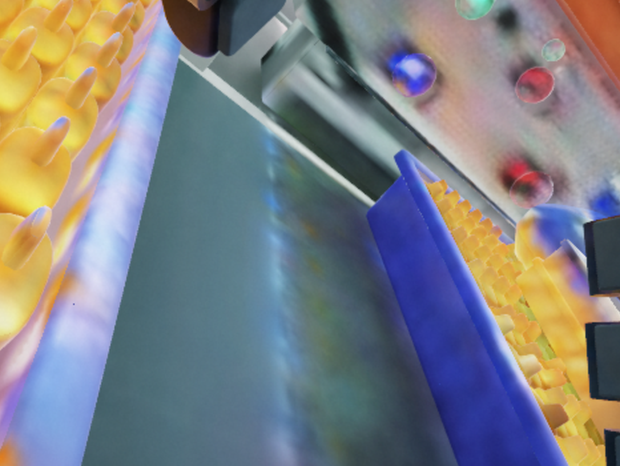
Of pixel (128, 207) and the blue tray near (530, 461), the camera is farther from the blue tray near (530, 461).
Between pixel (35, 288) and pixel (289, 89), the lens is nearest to pixel (35, 288).
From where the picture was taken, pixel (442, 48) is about 55cm away.
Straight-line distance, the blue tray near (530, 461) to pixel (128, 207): 33cm.
